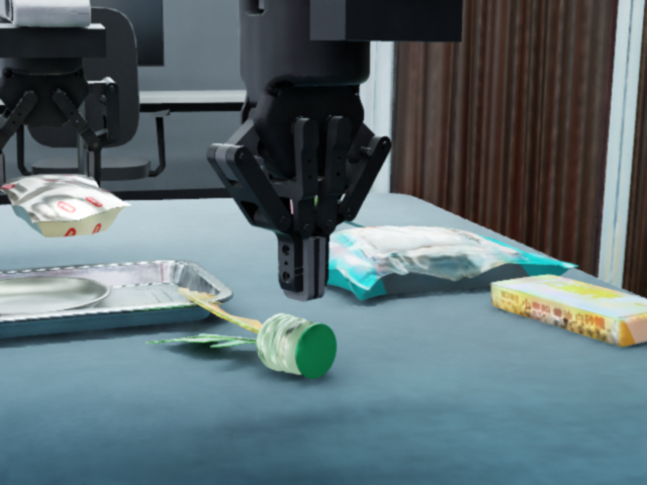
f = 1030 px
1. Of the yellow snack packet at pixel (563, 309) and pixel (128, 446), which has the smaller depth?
Pixel (128, 446)
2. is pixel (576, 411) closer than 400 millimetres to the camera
No
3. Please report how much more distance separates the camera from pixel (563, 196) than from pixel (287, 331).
Around 591 millimetres
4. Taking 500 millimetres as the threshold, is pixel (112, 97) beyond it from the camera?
Yes
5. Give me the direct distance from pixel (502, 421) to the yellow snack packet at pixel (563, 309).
Around 222 millimetres
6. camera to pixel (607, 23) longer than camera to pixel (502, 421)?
Yes
